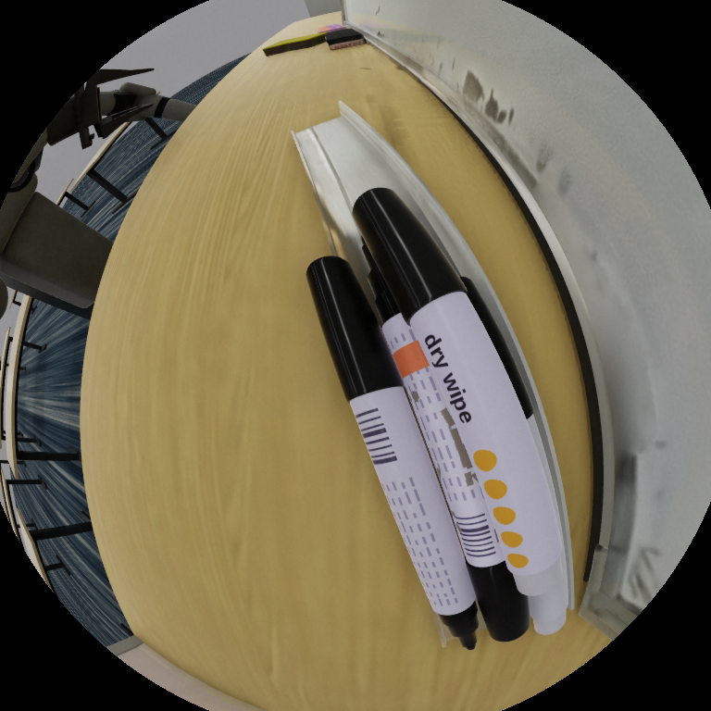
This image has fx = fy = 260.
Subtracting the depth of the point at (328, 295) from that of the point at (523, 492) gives -0.028 m.
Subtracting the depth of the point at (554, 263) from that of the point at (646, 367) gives -0.038 m.
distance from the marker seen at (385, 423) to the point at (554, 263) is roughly 0.092 m
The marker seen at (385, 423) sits 0.065 m from the camera.
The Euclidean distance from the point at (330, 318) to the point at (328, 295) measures 0.007 m.
